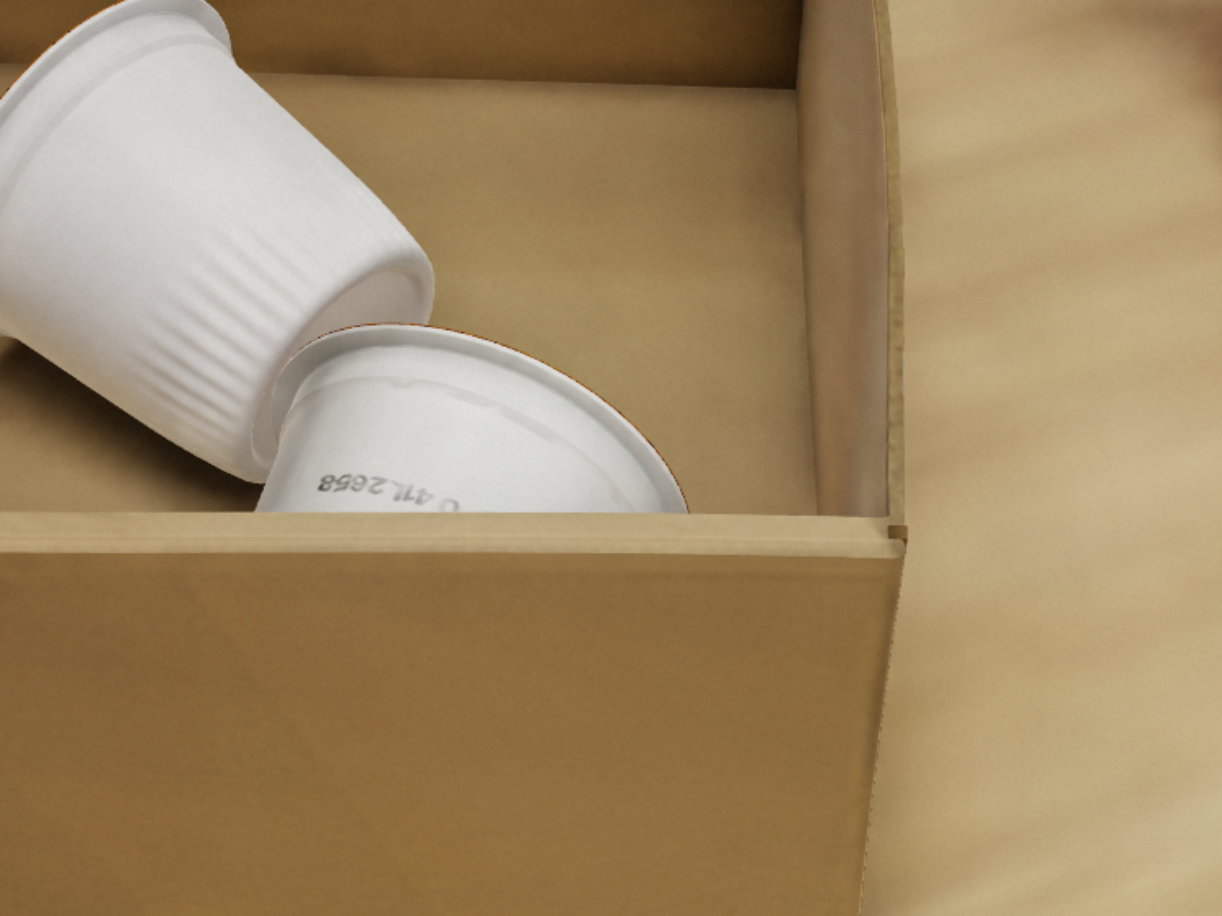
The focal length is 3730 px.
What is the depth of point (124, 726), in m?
0.362
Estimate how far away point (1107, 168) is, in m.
0.507
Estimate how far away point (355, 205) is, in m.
0.438
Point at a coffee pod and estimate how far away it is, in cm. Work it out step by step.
Location: (142, 143)
Edges: (55, 364), (301, 124)
Size in the image = sqrt((301 - 55)^2 + (364 - 124)^2) = 344 px
Real size: about 4.1 cm
Depth = focal length * real size / size in the image = 3730 * 4.1 / 344 = 44.5 cm
